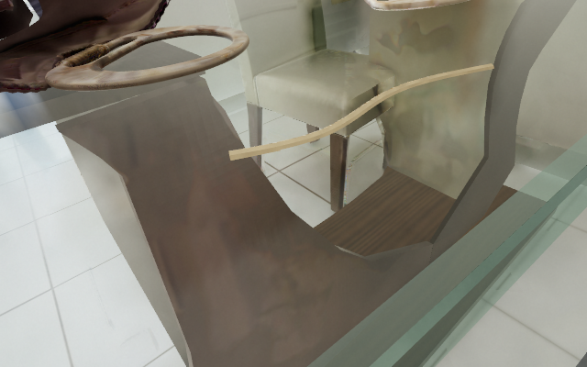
<question>If you measured from the camera, how much farther would point (61, 27) be than point (260, 149)? Use meters. Number only.</question>
<answer>0.190</answer>
<question>If you measured from the camera, how much farther would point (90, 33) be than point (43, 80)? Use meters. Number only.</question>
<answer>0.088</answer>
<question>What is the distance between the camera and point (166, 75)? Use meters. Number only.</question>
<answer>0.223</answer>
<question>What depth would a depth sensor at the camera report for point (60, 75)? Use meters. Number only.</question>
<answer>0.235</answer>
<question>From where this photo was taken, how far away is point (208, 60)? Use meters. Number only.</question>
<answer>0.236</answer>
